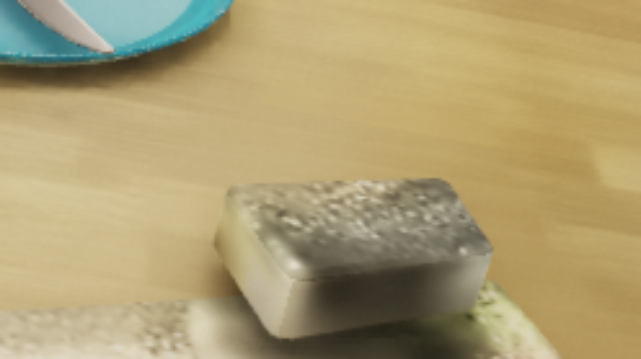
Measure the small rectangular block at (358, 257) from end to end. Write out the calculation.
Actual size: about 7.4 cm
Edge pixels: (224, 263), (493, 253)
Size in pixels = sqrt((493 - 224)^2 + (263 - 253)^2) = 269 px
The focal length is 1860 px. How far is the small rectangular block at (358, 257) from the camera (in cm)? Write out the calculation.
Distance = focal length * actual size / size in pixels = 1860 * 7.4 / 269 = 51.2 cm
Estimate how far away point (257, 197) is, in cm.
51.2
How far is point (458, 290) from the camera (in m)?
0.51
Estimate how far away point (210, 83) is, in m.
0.62
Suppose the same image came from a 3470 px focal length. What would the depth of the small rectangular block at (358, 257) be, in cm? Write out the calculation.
Distance = focal length * actual size / size in pixels = 3470 * 7.4 / 269 = 95.5 cm
